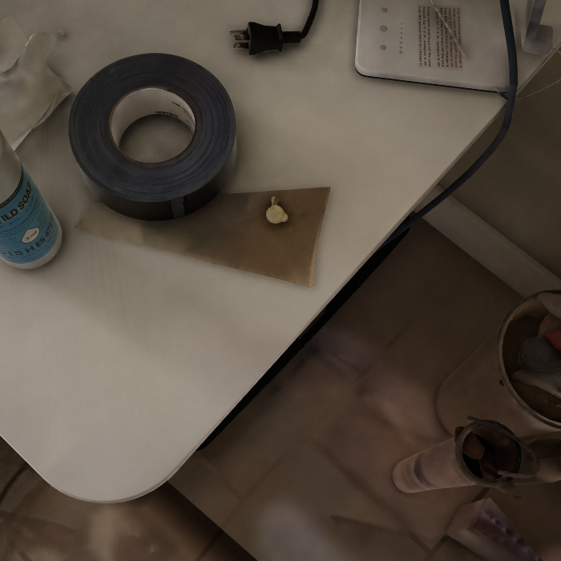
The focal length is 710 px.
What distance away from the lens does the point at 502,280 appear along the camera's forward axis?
58.44 inches

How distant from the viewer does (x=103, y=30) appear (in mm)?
749

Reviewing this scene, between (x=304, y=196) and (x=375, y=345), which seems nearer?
(x=304, y=196)

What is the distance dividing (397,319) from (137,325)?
2.891 feet

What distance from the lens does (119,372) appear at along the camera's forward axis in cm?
63.3

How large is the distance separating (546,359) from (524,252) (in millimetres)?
447

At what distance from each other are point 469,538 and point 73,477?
867 millimetres

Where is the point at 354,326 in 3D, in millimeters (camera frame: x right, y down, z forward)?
(150, 93, 1437)

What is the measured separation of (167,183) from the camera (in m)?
0.638

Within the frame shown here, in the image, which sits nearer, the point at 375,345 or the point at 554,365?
the point at 554,365

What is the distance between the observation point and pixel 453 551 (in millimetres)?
1307

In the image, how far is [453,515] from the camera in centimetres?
132.8

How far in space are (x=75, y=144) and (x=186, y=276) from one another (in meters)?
0.155

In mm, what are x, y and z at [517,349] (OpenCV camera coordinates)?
(349, 102, 1045)

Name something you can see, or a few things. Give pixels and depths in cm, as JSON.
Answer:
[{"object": "brown card", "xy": [234, 233], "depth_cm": 67.9}, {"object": "black power cord", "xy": [262, 35], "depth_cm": 72.5}, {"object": "tape roll", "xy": [123, 106], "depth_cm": 66.8}, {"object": "small bin", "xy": [466, 462], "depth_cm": 95.6}]

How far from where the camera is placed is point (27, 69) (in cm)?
67.1

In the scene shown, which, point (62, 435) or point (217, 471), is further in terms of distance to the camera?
point (217, 471)

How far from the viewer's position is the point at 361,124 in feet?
2.385
